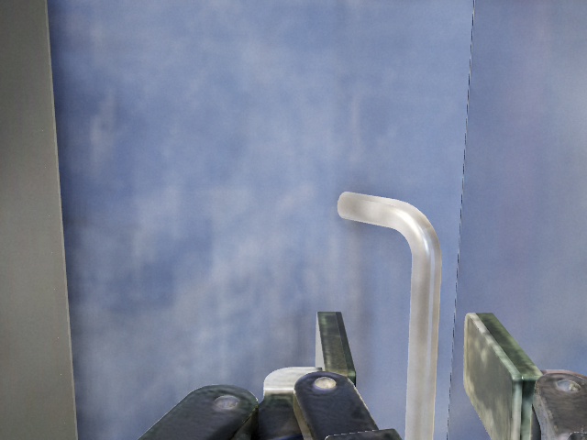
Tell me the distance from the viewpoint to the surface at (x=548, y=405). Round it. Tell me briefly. Roughly 4 in.
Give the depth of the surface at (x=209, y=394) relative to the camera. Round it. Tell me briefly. Estimated at 5 in.
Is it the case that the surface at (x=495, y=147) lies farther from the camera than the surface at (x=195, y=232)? Yes.
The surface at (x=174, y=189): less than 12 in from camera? Yes.
